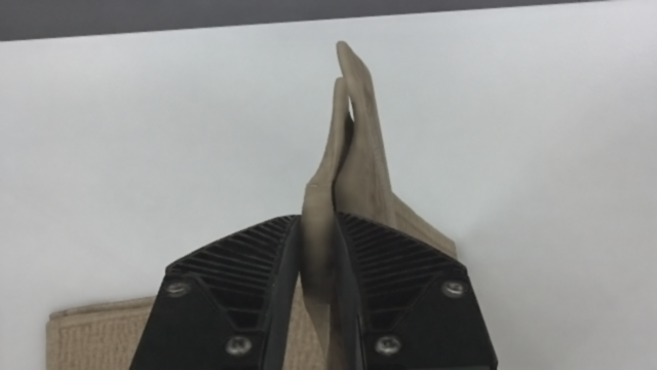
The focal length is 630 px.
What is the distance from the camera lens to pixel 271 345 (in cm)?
13.2

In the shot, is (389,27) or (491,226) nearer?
(491,226)

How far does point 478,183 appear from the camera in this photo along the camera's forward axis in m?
0.595

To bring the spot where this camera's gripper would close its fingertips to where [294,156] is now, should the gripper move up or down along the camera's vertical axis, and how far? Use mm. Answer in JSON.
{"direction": "up", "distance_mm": 42}

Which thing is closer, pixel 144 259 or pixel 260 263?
pixel 260 263

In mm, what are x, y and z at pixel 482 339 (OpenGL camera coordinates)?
(30, -30, -123)

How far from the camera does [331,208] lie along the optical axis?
183 mm

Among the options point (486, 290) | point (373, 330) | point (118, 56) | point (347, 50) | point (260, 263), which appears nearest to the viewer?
point (373, 330)

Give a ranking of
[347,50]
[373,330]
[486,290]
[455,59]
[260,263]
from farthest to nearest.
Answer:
[455,59] > [486,290] > [347,50] > [260,263] > [373,330]

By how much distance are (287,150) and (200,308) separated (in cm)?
50.9

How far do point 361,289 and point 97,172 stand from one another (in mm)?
590

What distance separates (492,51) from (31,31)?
1498 mm

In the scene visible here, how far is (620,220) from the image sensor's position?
0.564m

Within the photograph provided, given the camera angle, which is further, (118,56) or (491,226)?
(118,56)

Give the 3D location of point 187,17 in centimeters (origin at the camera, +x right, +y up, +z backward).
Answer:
(-36.8, 43.5, -164.3)

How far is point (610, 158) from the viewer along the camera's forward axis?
22.82 inches

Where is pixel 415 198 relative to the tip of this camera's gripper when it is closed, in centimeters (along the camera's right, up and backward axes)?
(8.6, 0.0, -41.1)

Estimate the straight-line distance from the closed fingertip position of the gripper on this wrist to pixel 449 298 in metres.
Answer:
0.064

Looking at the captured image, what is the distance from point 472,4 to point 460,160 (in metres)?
1.013

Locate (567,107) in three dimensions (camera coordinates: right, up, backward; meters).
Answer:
(0.227, 0.074, -0.599)

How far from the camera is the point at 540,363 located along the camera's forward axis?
1.792 ft

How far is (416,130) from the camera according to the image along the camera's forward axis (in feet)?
2.032

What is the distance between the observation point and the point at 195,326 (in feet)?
0.418

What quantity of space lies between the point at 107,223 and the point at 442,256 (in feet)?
1.845

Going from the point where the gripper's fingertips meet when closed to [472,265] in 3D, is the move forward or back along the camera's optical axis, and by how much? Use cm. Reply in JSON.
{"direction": "forward", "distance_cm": 38.6}

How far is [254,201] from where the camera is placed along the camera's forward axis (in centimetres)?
63.0

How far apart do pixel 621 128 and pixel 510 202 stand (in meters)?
0.124
